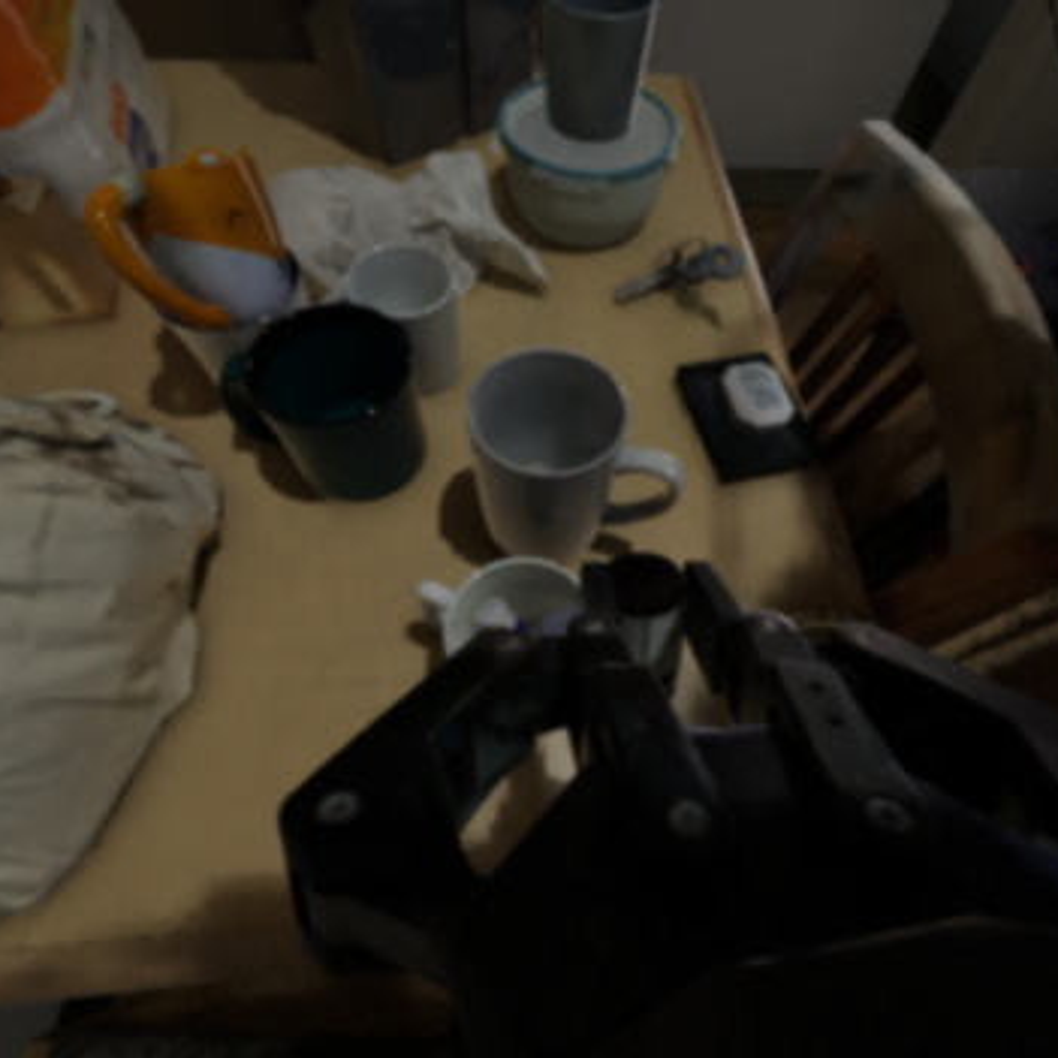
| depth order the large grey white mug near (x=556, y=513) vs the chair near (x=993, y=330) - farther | The chair |
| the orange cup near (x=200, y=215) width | 4.0 in |
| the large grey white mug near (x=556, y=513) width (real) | 3.7 in |
